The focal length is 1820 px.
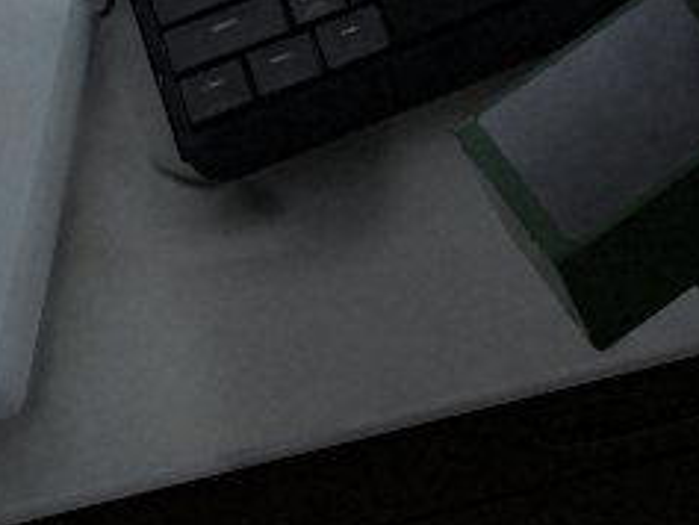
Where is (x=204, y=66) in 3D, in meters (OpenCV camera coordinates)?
(-0.048, -0.066, 0.624)

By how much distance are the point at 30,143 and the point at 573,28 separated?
0.182 metres

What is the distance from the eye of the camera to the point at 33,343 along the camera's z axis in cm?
62.3

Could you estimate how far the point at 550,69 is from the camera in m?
0.413

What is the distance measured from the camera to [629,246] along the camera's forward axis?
412 millimetres

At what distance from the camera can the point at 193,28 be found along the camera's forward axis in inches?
24.66

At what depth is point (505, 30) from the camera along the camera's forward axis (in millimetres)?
604

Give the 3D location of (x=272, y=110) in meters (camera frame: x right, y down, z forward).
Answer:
(-0.025, -0.051, 0.617)

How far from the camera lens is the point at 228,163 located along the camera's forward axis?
24.34 inches

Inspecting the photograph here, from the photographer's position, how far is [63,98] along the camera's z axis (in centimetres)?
63.4

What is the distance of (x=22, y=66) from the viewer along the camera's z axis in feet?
2.075

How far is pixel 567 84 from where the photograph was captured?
1.348ft

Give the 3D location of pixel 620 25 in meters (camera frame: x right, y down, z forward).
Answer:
(0.062, -0.054, 0.412)
